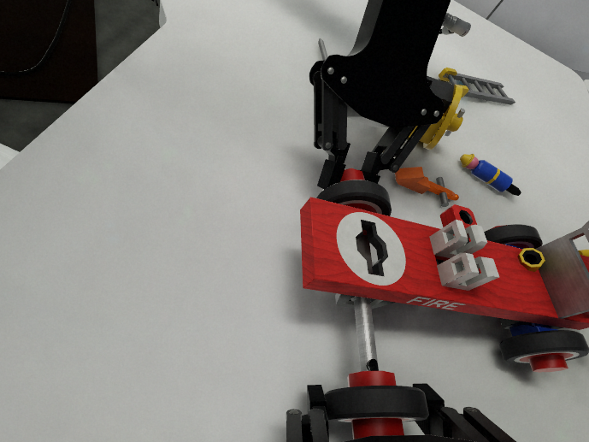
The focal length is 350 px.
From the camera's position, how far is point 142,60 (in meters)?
0.276

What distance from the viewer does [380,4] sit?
0.687ft

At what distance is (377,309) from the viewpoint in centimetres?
23.7

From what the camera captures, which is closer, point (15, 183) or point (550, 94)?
point (15, 183)

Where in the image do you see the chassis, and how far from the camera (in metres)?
[549,285], 0.239 metres

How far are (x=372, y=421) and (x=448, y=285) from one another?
0.086 metres

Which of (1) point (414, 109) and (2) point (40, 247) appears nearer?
(2) point (40, 247)

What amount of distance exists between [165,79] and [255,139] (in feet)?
0.276

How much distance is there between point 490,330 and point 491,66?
42.8 centimetres

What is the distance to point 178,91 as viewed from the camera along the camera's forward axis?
0.273 meters

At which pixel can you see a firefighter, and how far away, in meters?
[488, 173], 0.349 meters

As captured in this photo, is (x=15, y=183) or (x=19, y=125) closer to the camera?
(x=15, y=183)

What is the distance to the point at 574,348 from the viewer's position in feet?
0.712

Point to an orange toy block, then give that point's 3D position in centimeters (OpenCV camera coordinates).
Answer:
(413, 183), at (10.0, -3.2, 30.3)

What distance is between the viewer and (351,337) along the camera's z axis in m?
0.219

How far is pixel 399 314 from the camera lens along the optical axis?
0.791 feet

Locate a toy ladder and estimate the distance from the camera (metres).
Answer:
[445, 76], 0.438 metres

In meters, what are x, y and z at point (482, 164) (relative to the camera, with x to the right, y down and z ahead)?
(0.181, -0.054, 0.349)

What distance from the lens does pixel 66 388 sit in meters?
0.154

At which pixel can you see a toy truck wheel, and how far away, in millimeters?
(544,352), 222 millimeters

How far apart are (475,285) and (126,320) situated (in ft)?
0.622

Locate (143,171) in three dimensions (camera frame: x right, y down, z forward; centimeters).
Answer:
(-9.8, -3.2, 22.5)
